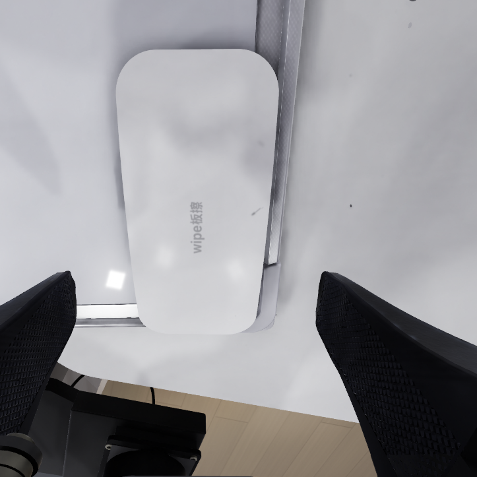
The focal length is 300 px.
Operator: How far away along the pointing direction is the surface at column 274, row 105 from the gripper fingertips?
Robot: about 2 cm
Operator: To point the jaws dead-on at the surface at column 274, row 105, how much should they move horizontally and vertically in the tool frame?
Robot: right: 3 cm, then up: 7 cm
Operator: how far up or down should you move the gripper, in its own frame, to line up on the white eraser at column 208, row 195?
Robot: up: 4 cm
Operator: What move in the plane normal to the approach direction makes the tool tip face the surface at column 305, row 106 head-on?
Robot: right: 5 cm, then up: 7 cm
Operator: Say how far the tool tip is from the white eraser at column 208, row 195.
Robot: about 4 cm
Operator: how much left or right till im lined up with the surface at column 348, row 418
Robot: right: 12 cm
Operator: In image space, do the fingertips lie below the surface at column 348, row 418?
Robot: no
